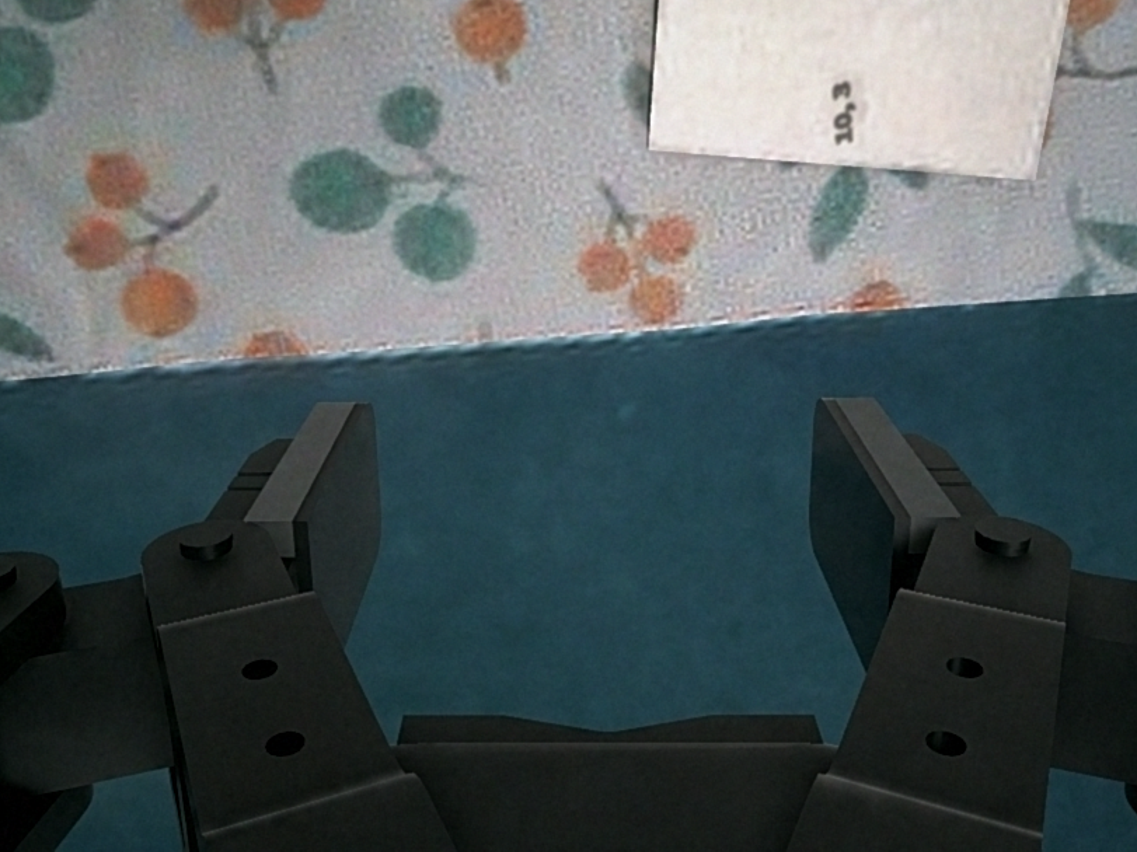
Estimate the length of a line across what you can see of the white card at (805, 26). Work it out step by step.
True span ≈ 14.2 cm
Edge pixels: (657, 15), (1061, 47)
Span in pixels = sqrt((1061 - 657)^2 + (47 - 15)^2) = 405 px
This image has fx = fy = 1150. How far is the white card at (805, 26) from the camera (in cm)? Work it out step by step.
Depth = focal length * true span / span in pixels = 1150 * 14.2 / 405 = 40.3 cm
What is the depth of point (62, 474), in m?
0.466
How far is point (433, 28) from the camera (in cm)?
41.0
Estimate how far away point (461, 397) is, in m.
0.452
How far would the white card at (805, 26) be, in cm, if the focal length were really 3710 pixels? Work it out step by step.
Depth = focal length * true span / span in pixels = 3710 * 14.2 / 405 = 130.1 cm
